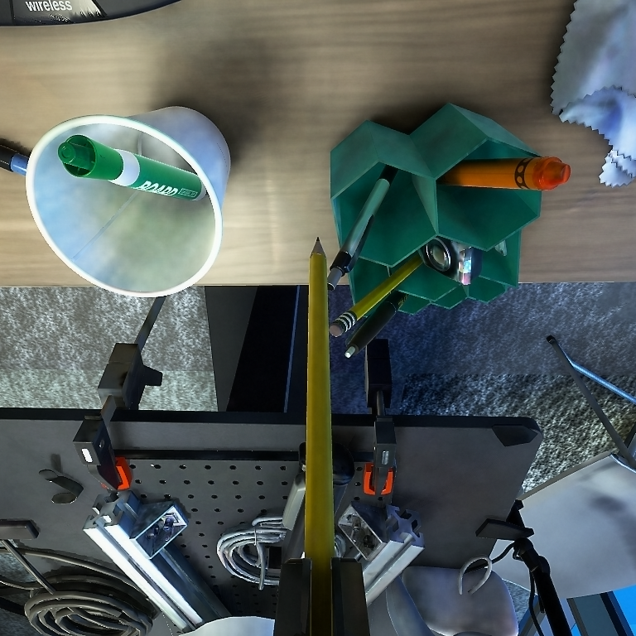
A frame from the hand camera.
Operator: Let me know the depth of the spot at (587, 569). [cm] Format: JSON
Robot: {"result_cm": 121.3}
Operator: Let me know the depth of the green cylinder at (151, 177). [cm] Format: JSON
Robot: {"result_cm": 24.0}
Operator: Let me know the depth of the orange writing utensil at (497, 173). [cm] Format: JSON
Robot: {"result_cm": 22.6}
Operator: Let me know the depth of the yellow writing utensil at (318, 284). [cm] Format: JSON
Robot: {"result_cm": 17.9}
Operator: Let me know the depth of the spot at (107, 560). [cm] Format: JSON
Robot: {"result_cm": 59.3}
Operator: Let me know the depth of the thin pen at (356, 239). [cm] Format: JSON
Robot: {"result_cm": 23.9}
